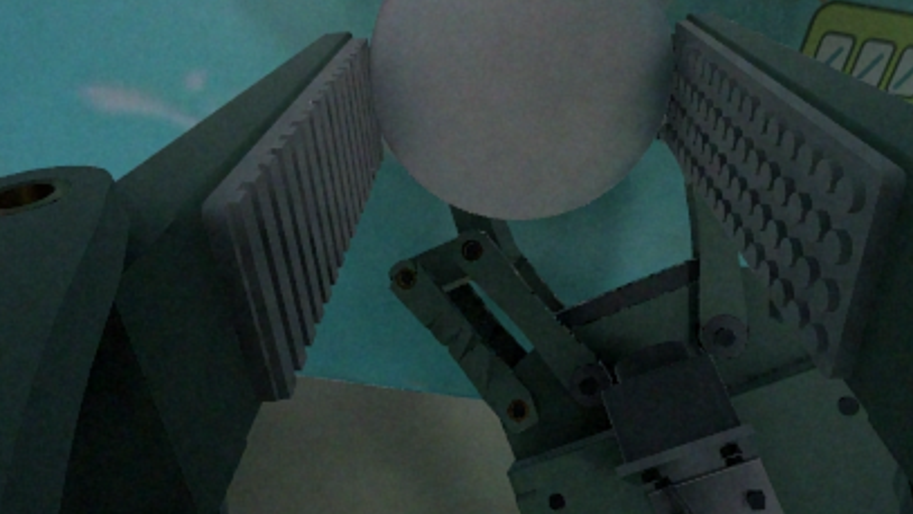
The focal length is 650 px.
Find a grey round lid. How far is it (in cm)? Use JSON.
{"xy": [512, 104], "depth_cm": 11.2}
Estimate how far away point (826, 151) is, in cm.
6.1
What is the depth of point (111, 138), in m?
0.264
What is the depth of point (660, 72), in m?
0.109
